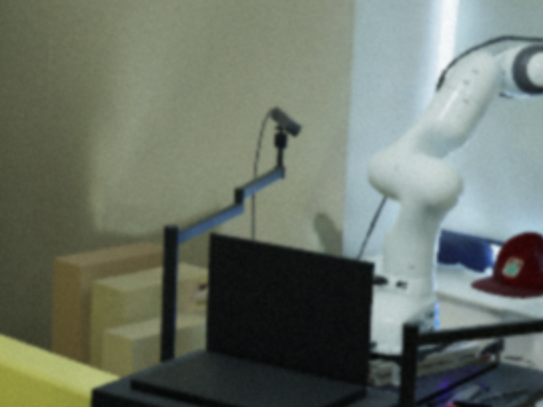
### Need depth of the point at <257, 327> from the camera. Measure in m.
approx. 3.65 metres

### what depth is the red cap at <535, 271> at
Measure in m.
approx. 4.61 metres

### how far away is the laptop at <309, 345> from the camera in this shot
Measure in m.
approx. 3.59 metres

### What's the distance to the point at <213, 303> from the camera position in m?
approx. 3.70 metres

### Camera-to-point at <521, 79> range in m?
approx. 3.94 metres

